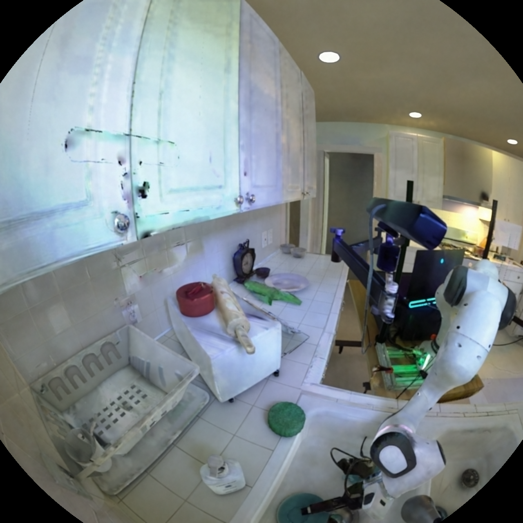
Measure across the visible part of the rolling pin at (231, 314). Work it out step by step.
Physical size: about 5.9 cm
Edge pixels: (222, 319), (242, 309)
Size in the image = sqrt((242 - 222)^2 + (319 - 309)^2) = 22 px
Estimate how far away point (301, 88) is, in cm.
107.2
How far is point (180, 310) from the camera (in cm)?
62.3
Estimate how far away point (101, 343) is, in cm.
54.4
